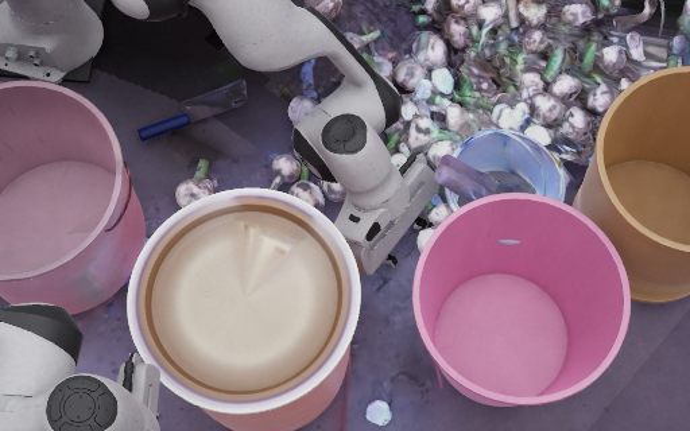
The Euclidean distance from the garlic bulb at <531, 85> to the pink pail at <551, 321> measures 0.40 m.
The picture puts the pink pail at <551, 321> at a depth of 1.83 m.
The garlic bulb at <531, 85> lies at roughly 1.91 m from the camera.
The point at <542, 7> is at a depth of 1.84 m.
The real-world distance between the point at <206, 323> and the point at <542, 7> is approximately 0.77 m.
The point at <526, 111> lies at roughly 1.90 m from the camera.
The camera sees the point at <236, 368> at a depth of 1.49 m.
